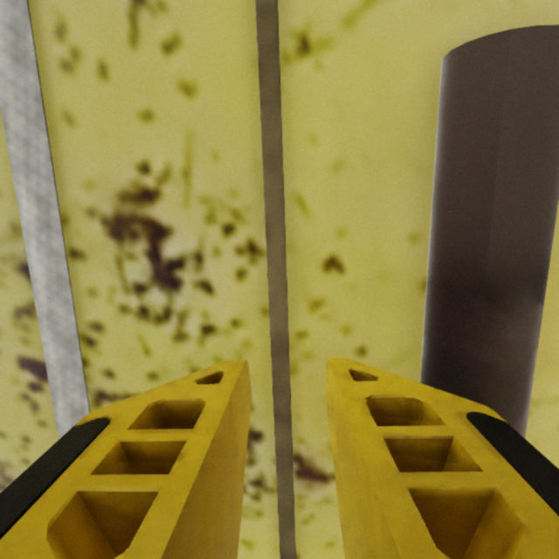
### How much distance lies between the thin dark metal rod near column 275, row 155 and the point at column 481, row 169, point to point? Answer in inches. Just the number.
2.2

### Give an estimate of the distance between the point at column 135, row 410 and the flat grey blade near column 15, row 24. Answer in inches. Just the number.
4.5

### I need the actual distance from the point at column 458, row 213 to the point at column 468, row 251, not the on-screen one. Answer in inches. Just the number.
0.4

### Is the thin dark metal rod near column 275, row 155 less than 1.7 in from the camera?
No

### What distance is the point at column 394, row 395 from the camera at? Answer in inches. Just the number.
2.7

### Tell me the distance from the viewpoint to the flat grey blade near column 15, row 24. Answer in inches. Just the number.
4.1

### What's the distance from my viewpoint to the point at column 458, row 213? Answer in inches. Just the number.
3.6

